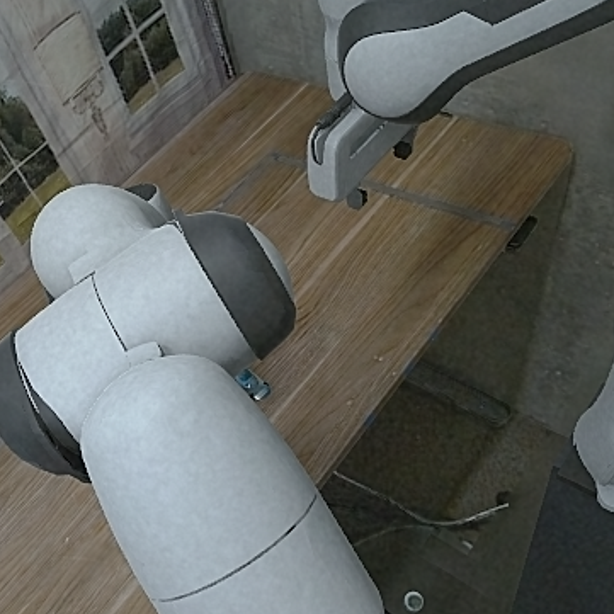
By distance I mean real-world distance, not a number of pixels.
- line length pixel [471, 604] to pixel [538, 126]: 1.05 m
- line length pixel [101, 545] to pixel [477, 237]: 0.74 m
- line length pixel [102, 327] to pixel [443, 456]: 1.57 m
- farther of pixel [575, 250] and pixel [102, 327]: Pixel [575, 250]
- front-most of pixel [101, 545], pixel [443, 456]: Pixel [101, 545]
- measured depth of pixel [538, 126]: 1.25 m
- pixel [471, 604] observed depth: 1.58 m
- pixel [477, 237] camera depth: 1.13 m
